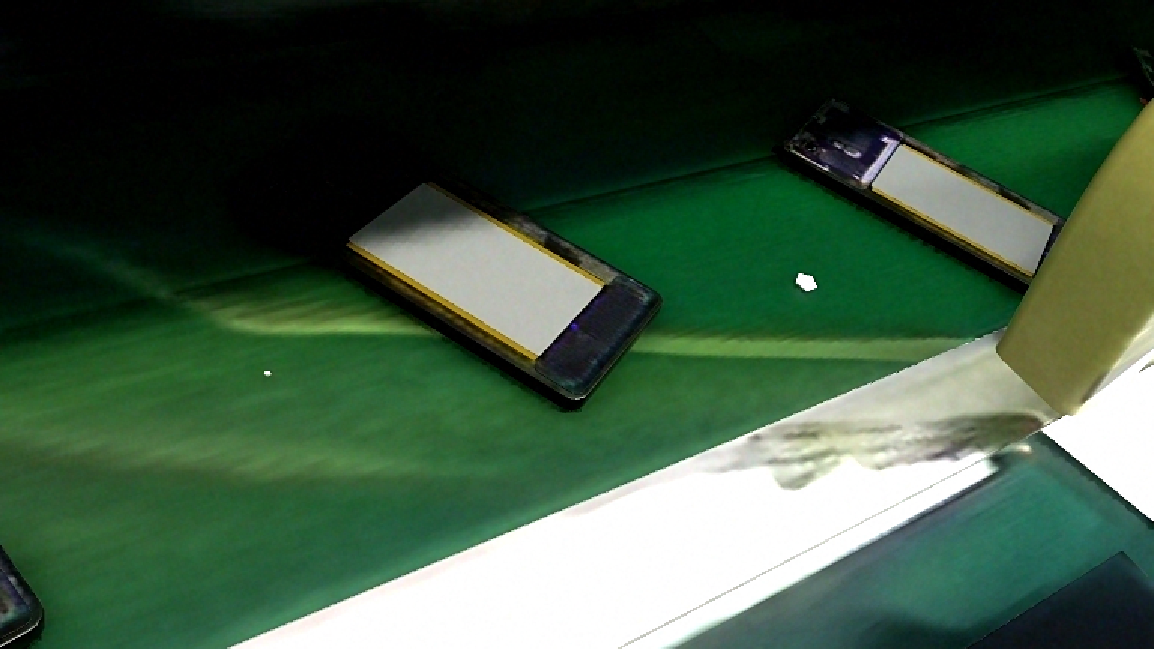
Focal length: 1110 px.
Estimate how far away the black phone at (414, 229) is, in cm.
45.9
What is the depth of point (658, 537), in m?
0.354
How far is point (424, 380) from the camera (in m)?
0.400
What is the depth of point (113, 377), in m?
0.366
